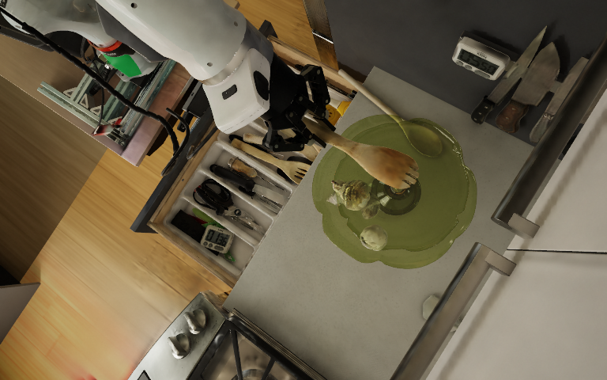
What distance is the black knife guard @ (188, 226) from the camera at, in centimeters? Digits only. 106.5
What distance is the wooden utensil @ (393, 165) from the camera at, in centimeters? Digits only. 54.2
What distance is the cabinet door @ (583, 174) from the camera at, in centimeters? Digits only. 25.9
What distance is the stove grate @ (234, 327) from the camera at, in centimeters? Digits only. 81.6
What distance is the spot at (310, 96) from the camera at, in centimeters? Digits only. 107.6
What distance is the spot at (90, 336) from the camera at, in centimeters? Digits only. 191.2
